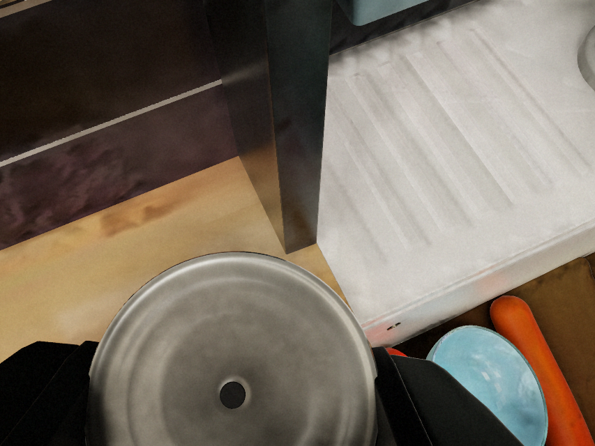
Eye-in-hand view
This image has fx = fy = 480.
front-most of point (x=245, y=179), point (x=153, y=339):
point (x=153, y=339)
range delta point (x=520, y=416) minus point (x=354, y=425) (meters):
0.201
point (x=202, y=132) depth (from camera) (meters):
0.174
point (x=12, y=380) camera distance (meters):
0.066
range to point (x=133, y=110) (meters):
0.149
